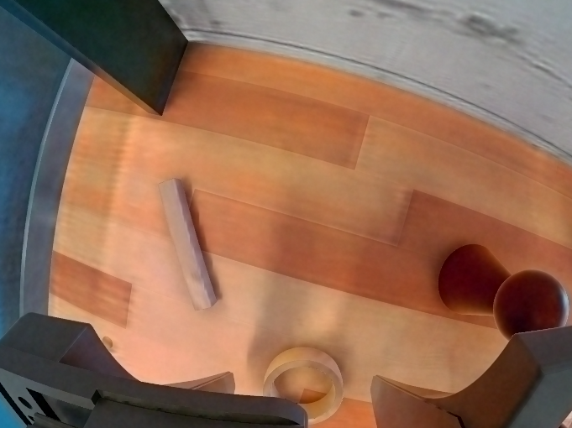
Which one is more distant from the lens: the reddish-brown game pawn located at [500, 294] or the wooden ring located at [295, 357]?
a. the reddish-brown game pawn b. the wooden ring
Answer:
b
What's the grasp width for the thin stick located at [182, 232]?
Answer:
1.2 centimetres.
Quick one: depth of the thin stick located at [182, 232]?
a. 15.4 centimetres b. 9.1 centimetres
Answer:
a
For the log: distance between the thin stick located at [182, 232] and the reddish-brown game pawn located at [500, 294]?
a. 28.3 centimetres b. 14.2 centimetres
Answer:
b
